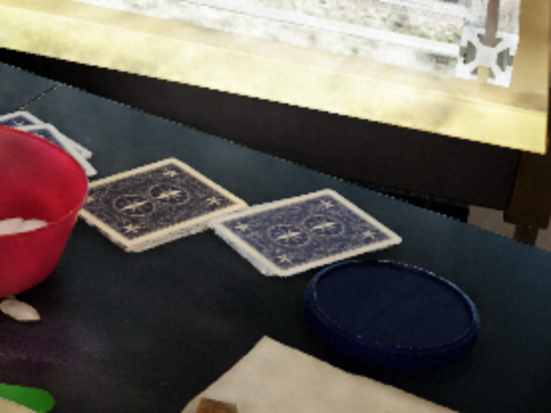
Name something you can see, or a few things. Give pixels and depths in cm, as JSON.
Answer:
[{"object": "dark blue lid", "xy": [400, 310], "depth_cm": 88.0}]

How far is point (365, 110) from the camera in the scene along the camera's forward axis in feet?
3.897

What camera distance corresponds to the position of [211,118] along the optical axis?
1.217 meters

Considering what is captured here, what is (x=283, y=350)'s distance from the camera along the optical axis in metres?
0.844

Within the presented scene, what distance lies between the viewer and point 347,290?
89.0 cm

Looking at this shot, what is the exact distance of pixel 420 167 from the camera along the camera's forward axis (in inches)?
47.69

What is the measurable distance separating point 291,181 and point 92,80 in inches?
10.33

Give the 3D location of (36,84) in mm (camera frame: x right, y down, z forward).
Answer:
(-145, -74, 1066)

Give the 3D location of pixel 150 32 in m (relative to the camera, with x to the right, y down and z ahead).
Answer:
(-0.085, -0.118, 1.189)

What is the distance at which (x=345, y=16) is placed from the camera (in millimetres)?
1194

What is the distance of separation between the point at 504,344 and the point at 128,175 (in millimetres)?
233

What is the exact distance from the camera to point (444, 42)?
3.914 ft

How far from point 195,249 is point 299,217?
6.8 cm

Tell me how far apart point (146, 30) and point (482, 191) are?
25.7 cm

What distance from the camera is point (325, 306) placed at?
873 mm
